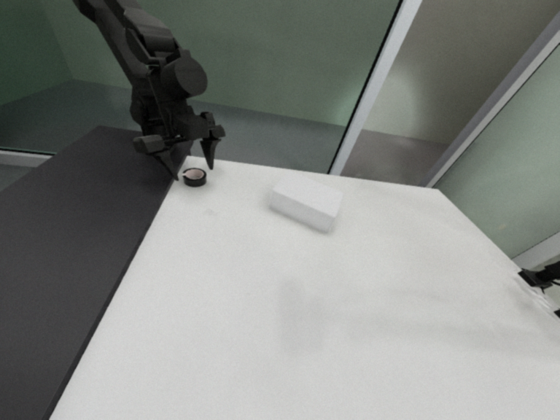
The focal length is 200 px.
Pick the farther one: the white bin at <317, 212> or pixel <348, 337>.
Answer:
white bin at <317, 212>
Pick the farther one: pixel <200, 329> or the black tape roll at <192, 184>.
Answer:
black tape roll at <192, 184>
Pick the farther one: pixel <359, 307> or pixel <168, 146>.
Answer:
pixel <168, 146>
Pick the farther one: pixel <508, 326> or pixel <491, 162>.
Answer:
pixel <491, 162>
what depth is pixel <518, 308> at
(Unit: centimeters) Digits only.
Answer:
41.3
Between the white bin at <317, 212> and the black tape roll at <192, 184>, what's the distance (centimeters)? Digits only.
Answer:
29.8
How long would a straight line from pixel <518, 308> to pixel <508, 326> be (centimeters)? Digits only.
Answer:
7.0
